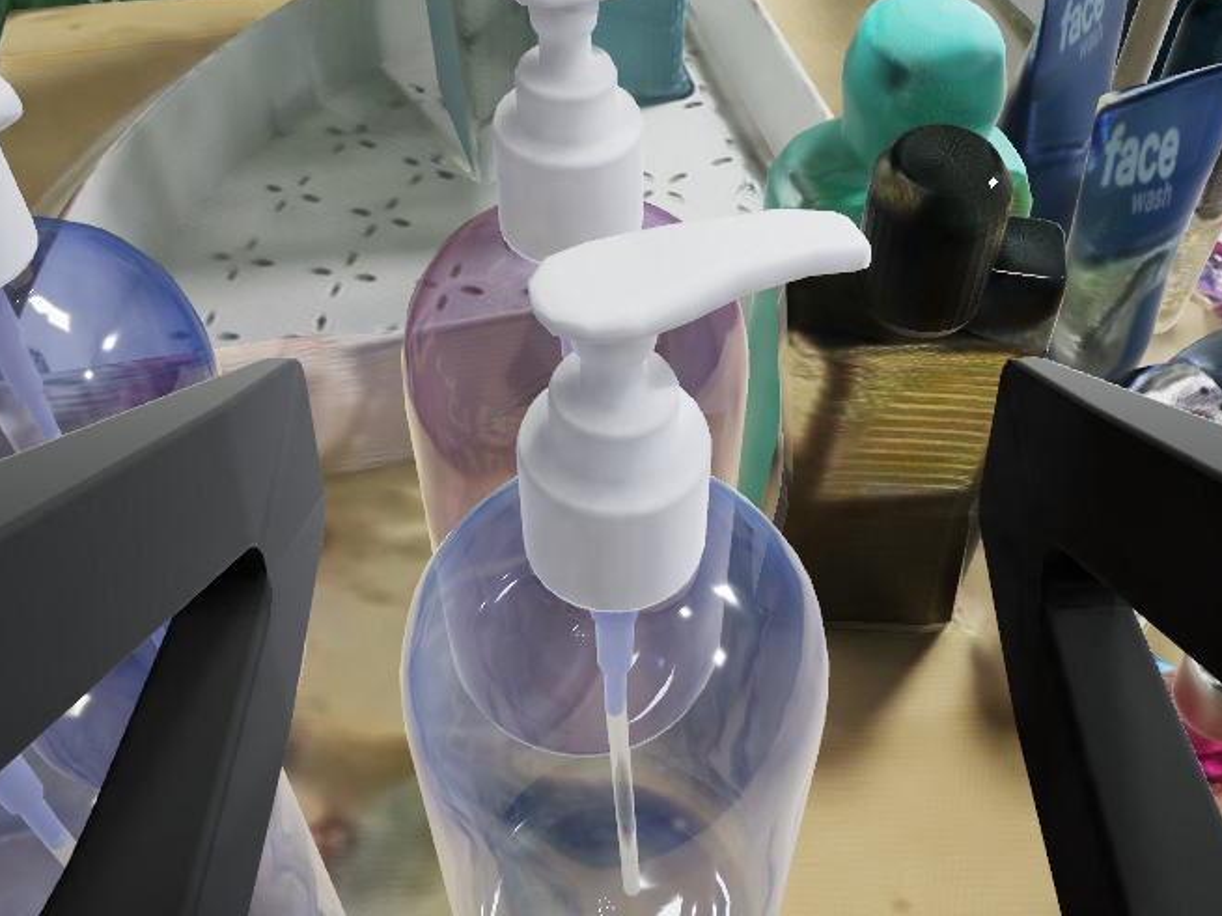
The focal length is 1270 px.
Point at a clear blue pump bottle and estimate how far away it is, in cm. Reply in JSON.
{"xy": [661, 771], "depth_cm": 18.2}
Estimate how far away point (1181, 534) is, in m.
0.062
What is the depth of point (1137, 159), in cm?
35.2
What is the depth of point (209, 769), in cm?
7.6
